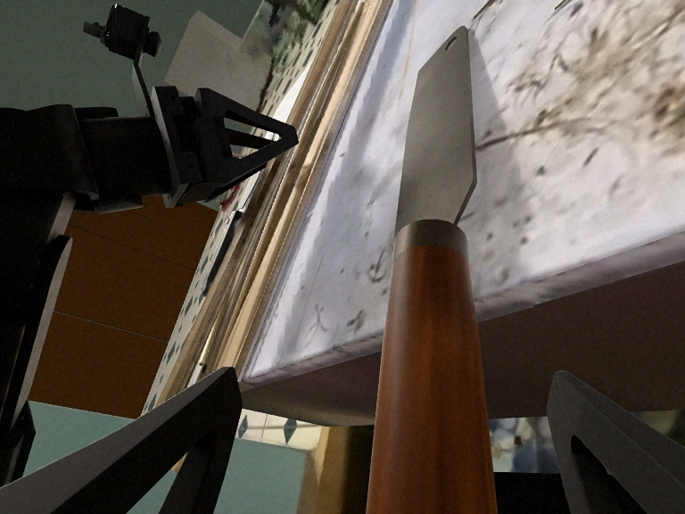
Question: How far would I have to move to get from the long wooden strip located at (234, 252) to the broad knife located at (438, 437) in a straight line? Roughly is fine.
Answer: 25 centimeters

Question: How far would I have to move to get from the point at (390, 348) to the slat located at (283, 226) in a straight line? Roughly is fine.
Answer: 29 centimeters

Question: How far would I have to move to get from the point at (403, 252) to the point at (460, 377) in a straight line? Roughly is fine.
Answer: 6 centimeters

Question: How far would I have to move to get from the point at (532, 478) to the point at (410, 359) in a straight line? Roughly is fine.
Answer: 48 centimeters

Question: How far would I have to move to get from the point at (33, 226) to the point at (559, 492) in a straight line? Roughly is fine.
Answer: 55 centimeters

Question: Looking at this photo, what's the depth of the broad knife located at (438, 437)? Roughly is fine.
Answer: 11 centimeters

